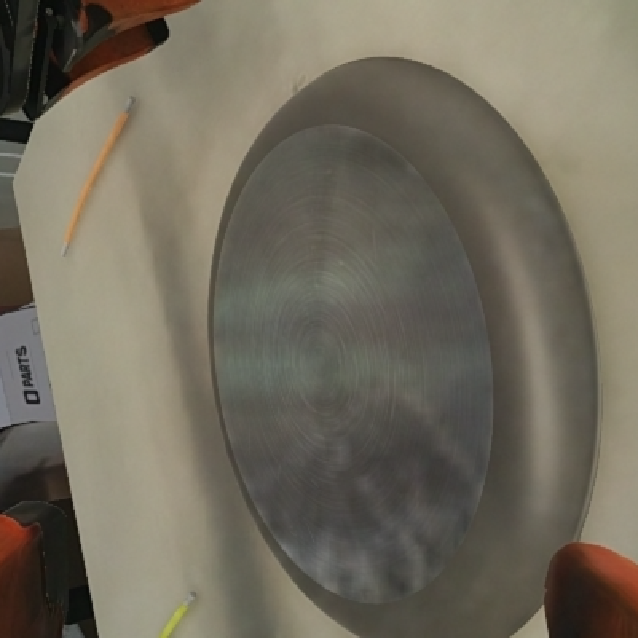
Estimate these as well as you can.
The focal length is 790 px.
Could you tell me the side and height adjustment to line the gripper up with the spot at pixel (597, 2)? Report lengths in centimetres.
7.9cm right; 9.5cm up

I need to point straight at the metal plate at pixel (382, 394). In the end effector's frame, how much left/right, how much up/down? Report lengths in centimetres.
2.0cm right; 4.2cm down

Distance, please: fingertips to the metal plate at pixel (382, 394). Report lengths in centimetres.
18.2cm

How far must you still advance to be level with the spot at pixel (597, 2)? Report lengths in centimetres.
14.5cm

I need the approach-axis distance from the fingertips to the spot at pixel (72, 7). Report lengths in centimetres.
18.8cm

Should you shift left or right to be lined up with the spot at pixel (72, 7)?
Left

